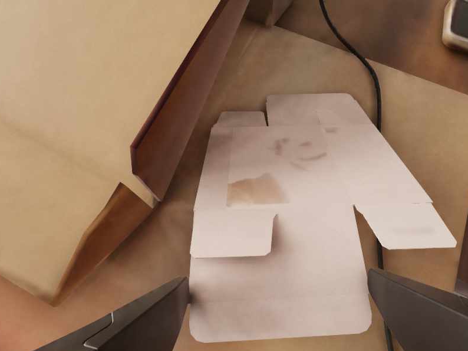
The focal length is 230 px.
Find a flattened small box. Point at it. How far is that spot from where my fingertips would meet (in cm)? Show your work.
Where the fingertips would meet: pixel (278, 284), depth ≈ 10.5 cm
Flattened small box: pixel (289, 202), depth ≈ 12.2 cm
Ahead = object depth − fingertip depth = 12.2 − 10.5 = 1.7 cm
Right of the fingertips ≈ 0.7 cm
Down from the fingertips ≈ -3.6 cm
Distance = √(ahead² + right² + down²) = √(1.7² + 0.7² + (-3.6)²) = 4.0 cm
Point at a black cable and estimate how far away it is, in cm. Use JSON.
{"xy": [379, 110], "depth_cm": 21.0}
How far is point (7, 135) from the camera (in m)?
0.186
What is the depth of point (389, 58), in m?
0.251
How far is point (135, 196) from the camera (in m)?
0.131
